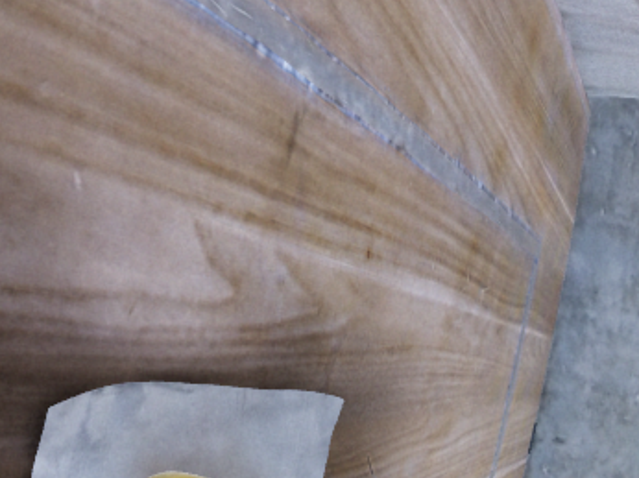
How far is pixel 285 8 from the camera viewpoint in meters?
0.278

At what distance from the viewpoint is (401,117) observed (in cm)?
39.3

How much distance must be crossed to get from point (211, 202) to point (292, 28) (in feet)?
0.273

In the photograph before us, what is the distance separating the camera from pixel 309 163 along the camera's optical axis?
31.3cm

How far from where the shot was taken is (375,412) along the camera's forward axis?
16.52 inches

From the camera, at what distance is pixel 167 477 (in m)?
0.226

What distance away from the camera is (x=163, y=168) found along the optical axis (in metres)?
0.231

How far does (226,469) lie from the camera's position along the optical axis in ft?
0.924

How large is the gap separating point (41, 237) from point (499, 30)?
44.0cm

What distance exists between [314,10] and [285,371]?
0.160m

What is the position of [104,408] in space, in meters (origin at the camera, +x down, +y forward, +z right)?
(0.053, 0.218, -0.070)

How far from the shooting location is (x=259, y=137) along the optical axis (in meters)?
0.277

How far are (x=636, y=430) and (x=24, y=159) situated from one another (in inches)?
36.13

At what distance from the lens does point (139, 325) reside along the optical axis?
0.230 m

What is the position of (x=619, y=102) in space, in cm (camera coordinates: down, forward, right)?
(-21.1, 98.9, 44.3)

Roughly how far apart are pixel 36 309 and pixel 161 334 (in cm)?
5.8

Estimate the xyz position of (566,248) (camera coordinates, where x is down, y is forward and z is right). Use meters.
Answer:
(0.010, 0.946, 0.340)
